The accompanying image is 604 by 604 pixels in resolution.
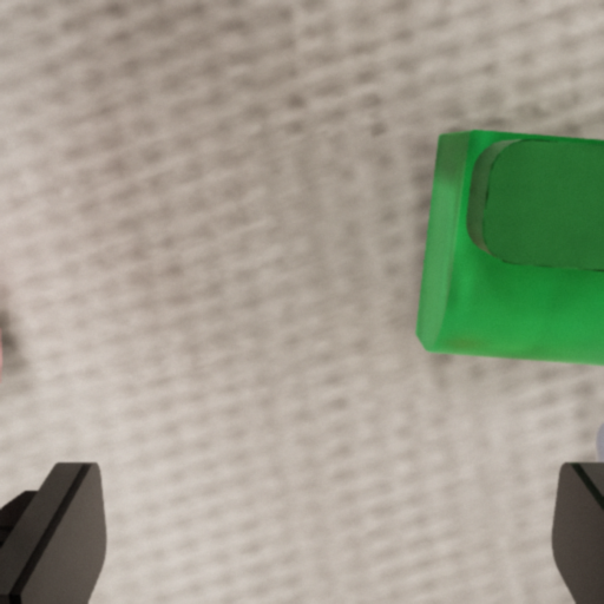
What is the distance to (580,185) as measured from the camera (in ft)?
0.50

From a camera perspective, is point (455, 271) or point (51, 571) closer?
point (51, 571)

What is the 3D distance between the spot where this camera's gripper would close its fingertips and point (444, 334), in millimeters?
62

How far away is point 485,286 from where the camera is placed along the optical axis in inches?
6.86

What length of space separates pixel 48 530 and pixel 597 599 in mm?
88

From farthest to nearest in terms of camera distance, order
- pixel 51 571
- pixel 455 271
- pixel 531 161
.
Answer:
1. pixel 455 271
2. pixel 531 161
3. pixel 51 571

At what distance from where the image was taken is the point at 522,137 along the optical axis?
0.546ft

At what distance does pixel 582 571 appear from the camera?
0.12 meters

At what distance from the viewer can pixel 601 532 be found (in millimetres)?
112

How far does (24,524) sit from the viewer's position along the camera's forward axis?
10.7cm

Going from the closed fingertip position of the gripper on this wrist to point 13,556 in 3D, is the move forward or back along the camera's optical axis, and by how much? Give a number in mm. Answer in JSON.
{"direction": "back", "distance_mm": 37}

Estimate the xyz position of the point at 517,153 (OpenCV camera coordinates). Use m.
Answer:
(0.047, -0.032, 0.151)

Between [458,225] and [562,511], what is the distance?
0.07 meters

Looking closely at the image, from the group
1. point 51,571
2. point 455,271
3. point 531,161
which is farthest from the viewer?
point 455,271

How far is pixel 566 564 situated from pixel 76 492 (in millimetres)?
87

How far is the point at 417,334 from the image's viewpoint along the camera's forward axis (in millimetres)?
215

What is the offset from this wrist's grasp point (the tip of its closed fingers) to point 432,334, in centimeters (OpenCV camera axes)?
(3.1, -2.8, 5.5)

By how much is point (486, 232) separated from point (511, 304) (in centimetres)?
2.9

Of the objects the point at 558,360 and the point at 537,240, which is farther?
the point at 558,360

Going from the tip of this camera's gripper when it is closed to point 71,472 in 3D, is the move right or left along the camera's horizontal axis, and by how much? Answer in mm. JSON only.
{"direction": "left", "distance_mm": 46}

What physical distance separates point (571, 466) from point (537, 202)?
5.9cm

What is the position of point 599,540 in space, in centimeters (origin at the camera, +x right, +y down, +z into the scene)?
(4.8, 3.8, 11.2)

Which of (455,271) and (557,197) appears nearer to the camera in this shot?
(557,197)

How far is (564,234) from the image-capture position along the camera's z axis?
0.15 meters

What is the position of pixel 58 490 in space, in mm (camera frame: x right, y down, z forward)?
(-41, 31, 116)

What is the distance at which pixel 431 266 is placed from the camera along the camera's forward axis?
0.660 ft

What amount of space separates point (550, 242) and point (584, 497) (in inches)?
2.36
